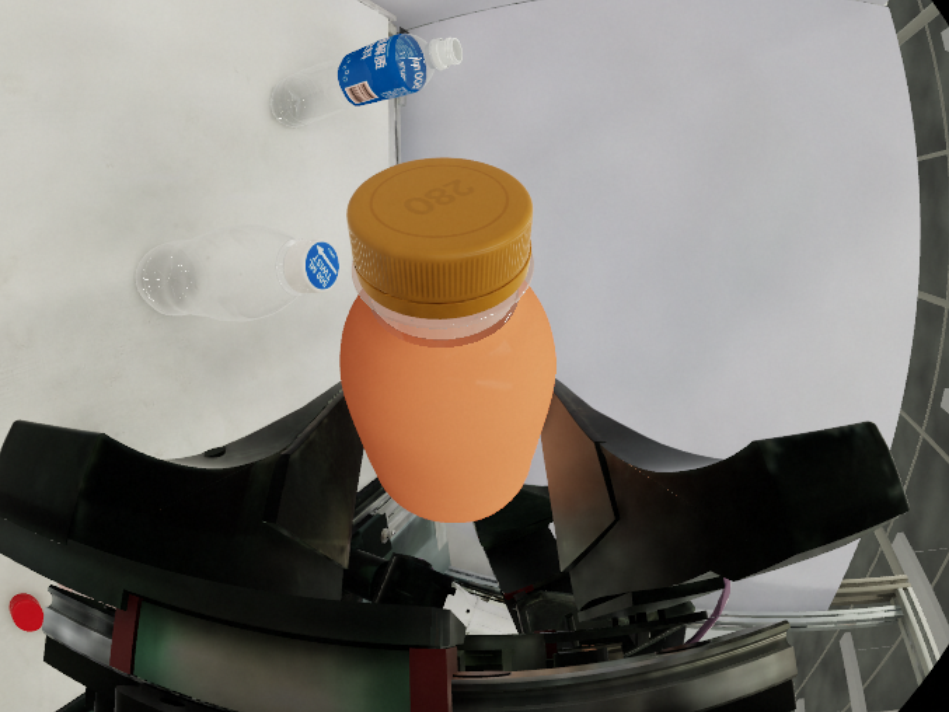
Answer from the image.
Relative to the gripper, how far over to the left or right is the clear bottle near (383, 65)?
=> left 2.6 inches
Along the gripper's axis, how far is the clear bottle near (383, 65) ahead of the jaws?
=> 12.7 inches
